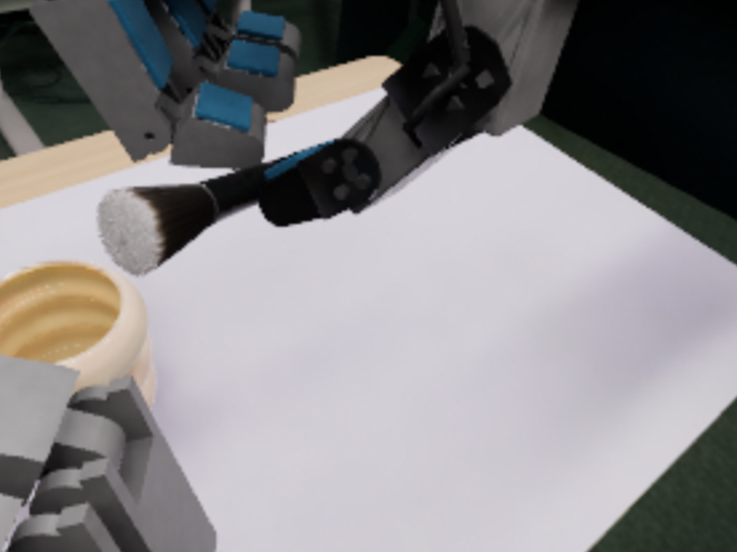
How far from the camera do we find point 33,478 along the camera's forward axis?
12.9cm

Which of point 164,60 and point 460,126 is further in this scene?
point 164,60

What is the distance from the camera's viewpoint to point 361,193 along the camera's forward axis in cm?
18.7

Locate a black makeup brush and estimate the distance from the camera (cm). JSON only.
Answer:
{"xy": [126, 214], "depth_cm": 17.8}

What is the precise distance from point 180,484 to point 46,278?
0.333 meters

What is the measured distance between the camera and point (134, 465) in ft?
0.492

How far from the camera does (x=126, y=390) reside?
148 mm

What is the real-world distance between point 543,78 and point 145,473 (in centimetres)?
13.3

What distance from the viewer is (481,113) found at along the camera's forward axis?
157mm

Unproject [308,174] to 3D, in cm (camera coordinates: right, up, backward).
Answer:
(-1.7, 2.9, -19.4)

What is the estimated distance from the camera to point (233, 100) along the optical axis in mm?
230

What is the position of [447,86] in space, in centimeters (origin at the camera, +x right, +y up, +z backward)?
(1.8, 4.4, -15.5)

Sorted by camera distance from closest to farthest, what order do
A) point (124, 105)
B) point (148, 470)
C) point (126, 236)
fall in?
point (148, 470)
point (126, 236)
point (124, 105)

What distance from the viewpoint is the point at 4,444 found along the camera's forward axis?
0.415ft

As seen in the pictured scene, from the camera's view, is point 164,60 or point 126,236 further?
point 164,60

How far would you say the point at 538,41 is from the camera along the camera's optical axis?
15.5cm

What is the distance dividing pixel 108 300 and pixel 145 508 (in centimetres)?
33.5
